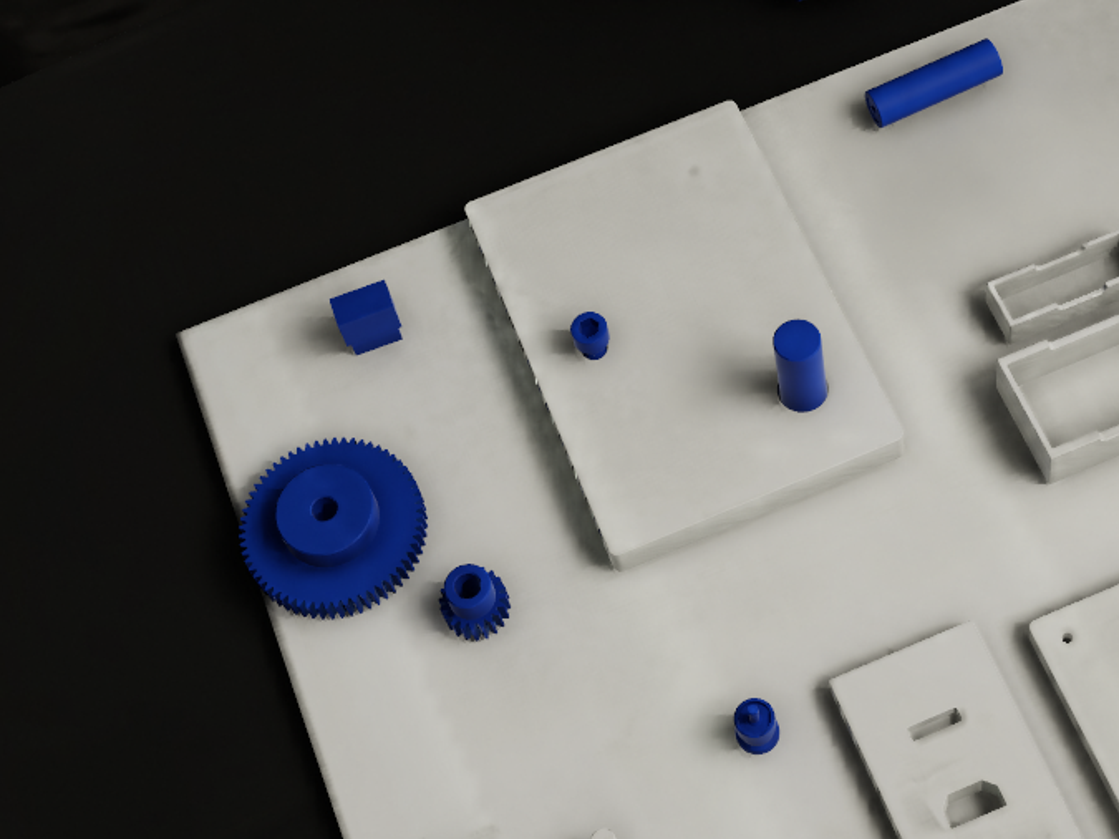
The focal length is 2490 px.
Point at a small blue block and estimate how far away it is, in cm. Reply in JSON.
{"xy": [370, 322], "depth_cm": 86.5}
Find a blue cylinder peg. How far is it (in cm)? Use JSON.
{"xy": [799, 365], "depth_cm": 80.8}
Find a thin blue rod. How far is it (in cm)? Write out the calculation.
Pixel: (972, 73)
Endpoints: (868, 111), (998, 54)
Span in pixels = √((998 − 868)² + (111 − 54)²) = 142 px
True span ≈ 5.1 cm
Depth = focal length × true span ÷ span in pixels = 2490 × 5.1 ÷ 142 = 89.4 cm
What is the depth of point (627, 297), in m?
0.866
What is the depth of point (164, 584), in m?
0.851
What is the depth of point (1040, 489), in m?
0.825
